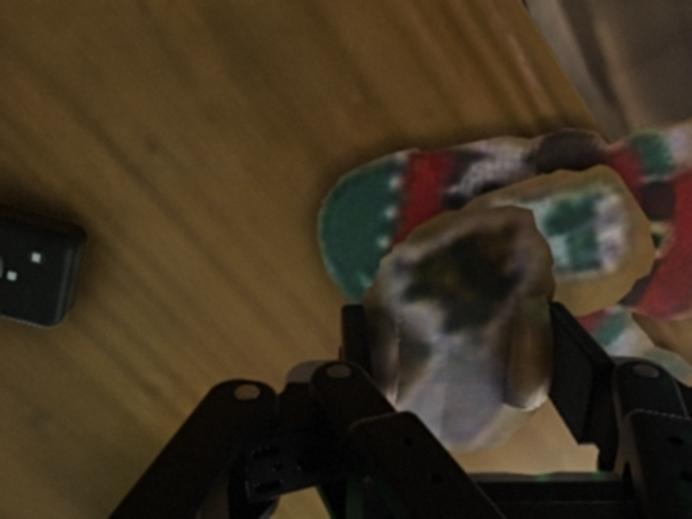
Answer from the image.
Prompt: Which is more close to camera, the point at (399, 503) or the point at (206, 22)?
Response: the point at (399, 503)

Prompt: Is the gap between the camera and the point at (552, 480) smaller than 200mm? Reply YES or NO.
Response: YES

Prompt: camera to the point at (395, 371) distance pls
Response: approximately 157mm

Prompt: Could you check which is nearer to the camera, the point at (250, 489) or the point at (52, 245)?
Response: the point at (250, 489)

